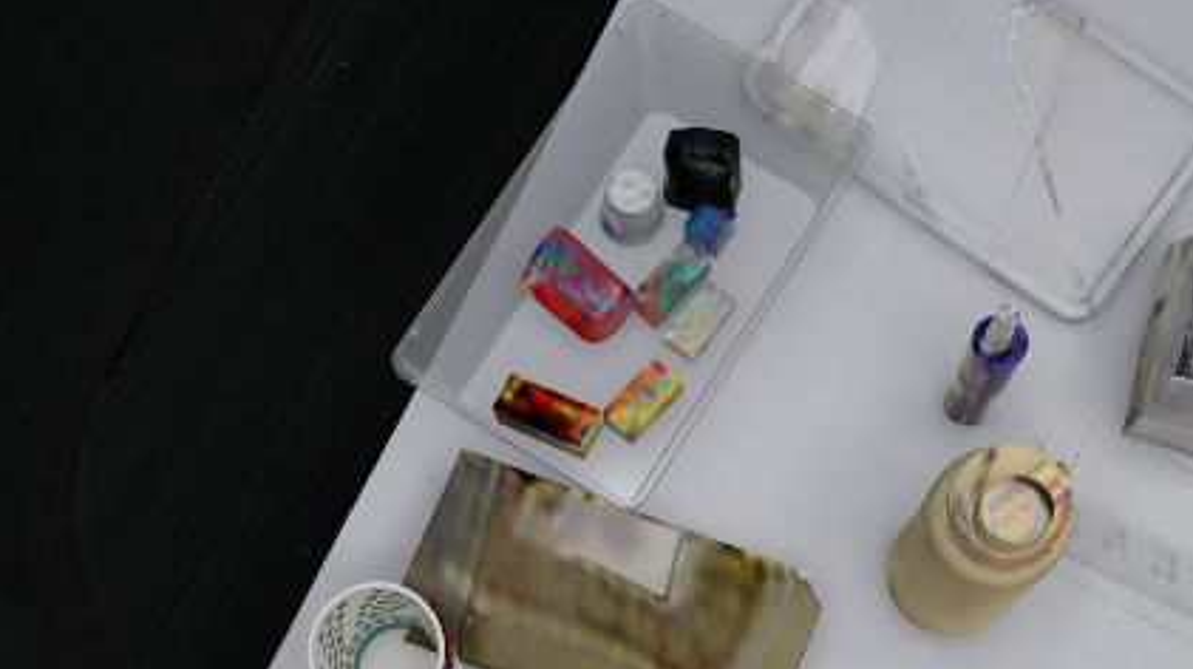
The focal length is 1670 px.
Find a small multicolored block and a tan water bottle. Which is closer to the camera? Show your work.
Small multicolored block: pixel (556, 418), depth ~ 120.5 cm
Tan water bottle: pixel (998, 540), depth ~ 96.8 cm
Depths: 96.8 < 120.5
Closer: tan water bottle
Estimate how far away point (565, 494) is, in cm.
118.3
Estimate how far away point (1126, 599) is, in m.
1.223
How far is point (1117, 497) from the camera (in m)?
1.237
